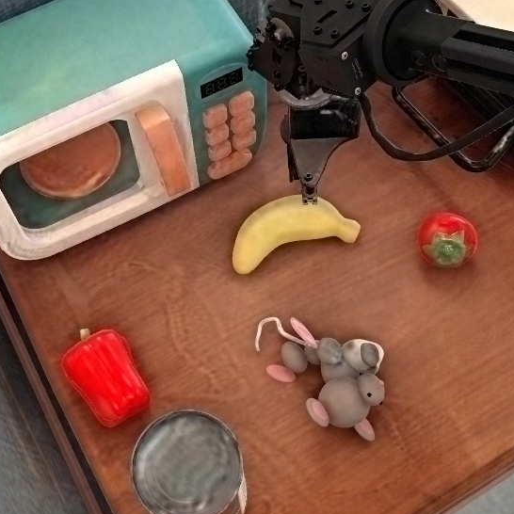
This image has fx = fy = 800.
Operator: How wide is the red bell pepper at (112, 375) where the fingers would close on it, in inches? Answer in JSON.
Robot: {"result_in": 1.7}
Operator: real length of the red bell pepper at (112, 375), in inches? Answer in JSON.
Robot: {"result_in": 2.6}
Operator: Estimate the camera's range to the yellow banana at (262, 236). Measure in inches. Answer in JSON.
Robot: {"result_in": 22.9}
Operator: Please work out how wide the red fruit at (438, 232) is. Measure in inches. Answer in JSON.
Robot: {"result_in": 1.6}
